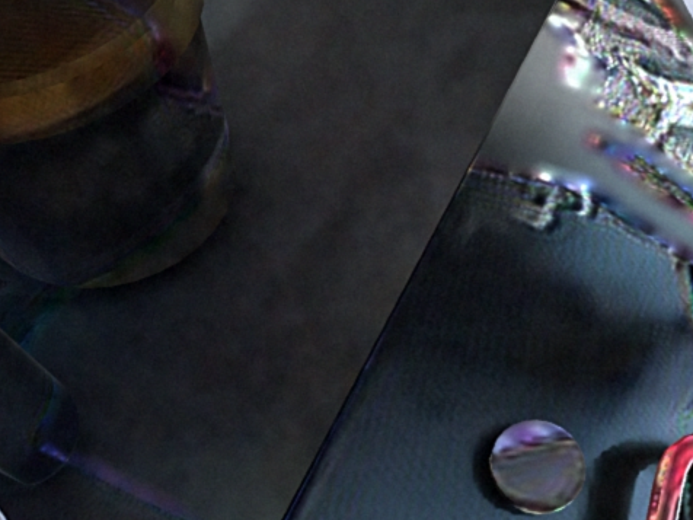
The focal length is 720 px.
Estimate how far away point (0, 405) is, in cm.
21.6
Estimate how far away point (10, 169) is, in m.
0.226
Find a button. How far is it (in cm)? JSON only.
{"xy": [548, 472], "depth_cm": 15.6}
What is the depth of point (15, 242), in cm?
26.6
